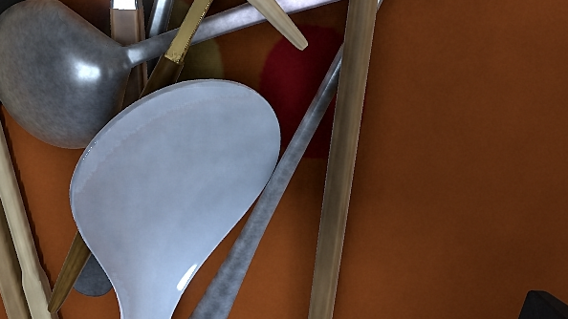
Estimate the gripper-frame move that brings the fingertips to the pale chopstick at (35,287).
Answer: Left 6.8 centimeters / down 5.1 centimeters / forward 5.3 centimeters.
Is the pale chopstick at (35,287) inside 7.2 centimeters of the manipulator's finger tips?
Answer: Nope.
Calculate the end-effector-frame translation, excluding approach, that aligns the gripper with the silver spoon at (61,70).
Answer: Left 4.7 centimeters / up 2.4 centimeters.
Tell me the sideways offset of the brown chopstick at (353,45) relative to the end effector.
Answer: Right 2.2 centimeters.
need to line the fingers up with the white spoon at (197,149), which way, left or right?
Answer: Left.
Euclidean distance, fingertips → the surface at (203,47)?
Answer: Approx. 7.0 centimeters.
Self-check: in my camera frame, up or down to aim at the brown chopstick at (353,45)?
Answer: Up.
